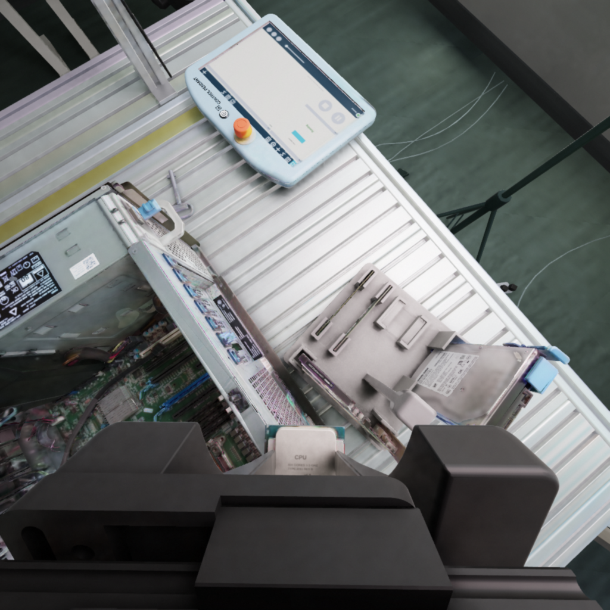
Prompt: Give the lateral move that would center the gripper on the expansion card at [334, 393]. [mm]
Response: right: 37

Prompt: How far to go forward till I'm level with the expansion card? [mm] Digits only.
Response: 123

